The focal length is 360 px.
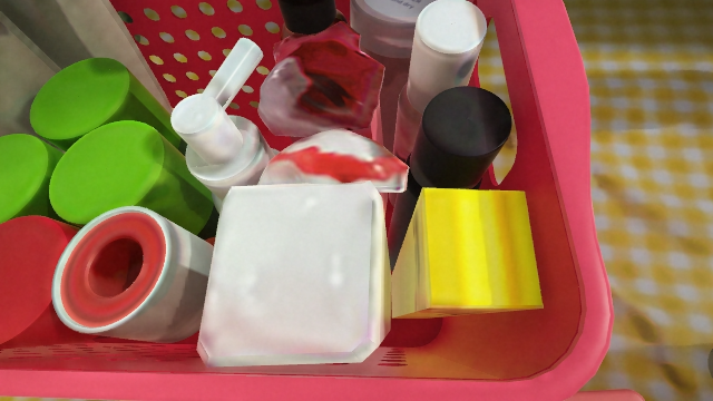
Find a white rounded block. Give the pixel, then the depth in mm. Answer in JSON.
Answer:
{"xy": [319, 245], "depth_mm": 87}

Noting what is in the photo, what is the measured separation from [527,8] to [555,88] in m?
0.030

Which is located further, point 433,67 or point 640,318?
point 640,318

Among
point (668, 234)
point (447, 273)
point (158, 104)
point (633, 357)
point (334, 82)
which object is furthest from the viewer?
point (668, 234)

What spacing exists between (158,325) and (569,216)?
109 mm

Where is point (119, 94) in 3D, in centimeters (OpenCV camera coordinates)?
(-9.1, -4.1, 13.7)

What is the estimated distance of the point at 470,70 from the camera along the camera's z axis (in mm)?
124

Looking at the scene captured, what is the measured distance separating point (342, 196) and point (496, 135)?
47 mm

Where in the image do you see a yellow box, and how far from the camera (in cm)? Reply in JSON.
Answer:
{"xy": [468, 247], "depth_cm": 9.2}

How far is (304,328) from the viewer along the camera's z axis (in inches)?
3.12

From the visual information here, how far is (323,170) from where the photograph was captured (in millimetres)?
96

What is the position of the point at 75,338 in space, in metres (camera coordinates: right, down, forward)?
(-0.094, 0.046, 0.119)

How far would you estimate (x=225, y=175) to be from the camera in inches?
4.61

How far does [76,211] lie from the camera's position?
0.378ft

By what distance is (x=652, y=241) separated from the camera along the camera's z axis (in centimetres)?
21.0

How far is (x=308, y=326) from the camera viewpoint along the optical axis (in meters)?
0.079

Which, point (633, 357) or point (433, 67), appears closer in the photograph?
point (433, 67)

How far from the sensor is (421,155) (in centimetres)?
11.2

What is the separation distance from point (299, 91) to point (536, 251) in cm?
8.2
